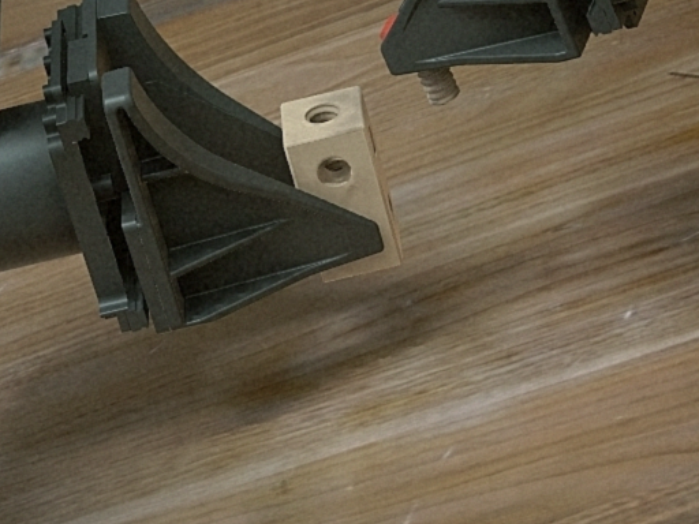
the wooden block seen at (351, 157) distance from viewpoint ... 145 centimeters.
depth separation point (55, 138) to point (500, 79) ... 21 centimeters.
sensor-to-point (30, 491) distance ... 150 centimeters.
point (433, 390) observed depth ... 147 centimeters.
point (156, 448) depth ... 150 centimeters.
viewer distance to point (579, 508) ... 139 centimeters.
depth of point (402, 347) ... 150 centimeters.
